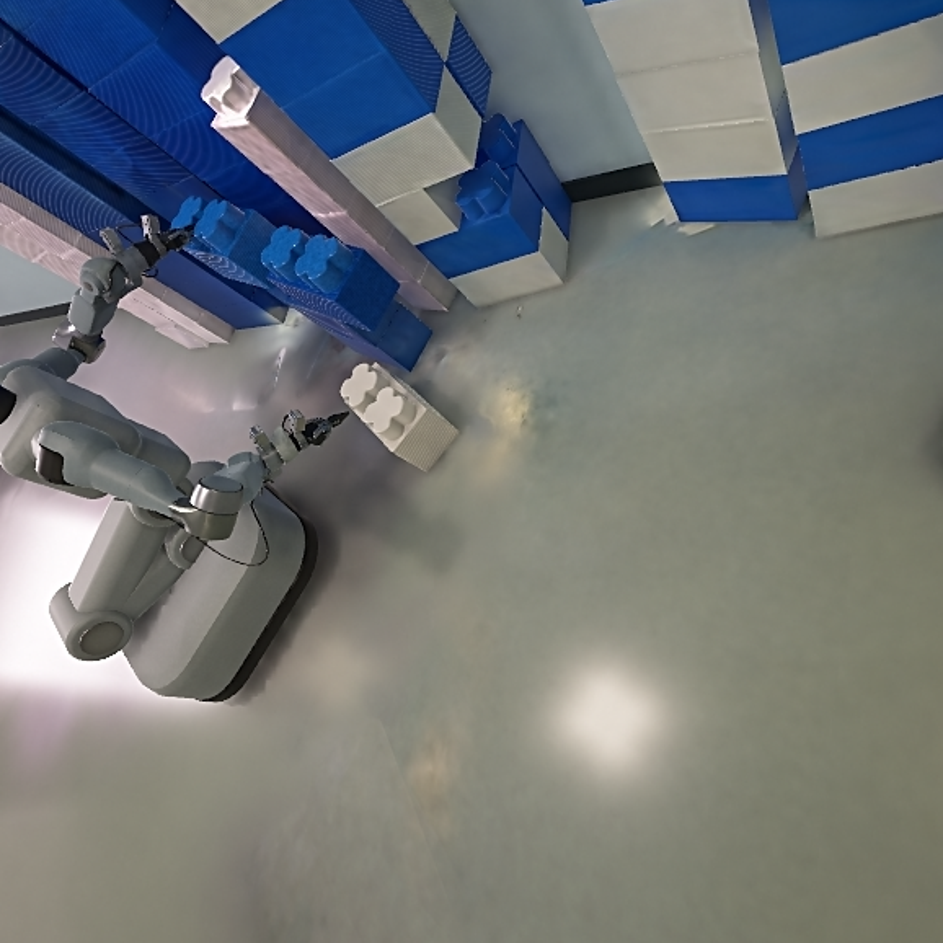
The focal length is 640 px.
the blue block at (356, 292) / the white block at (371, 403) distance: 1 foot
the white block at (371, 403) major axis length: 1 foot
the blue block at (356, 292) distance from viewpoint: 5 feet
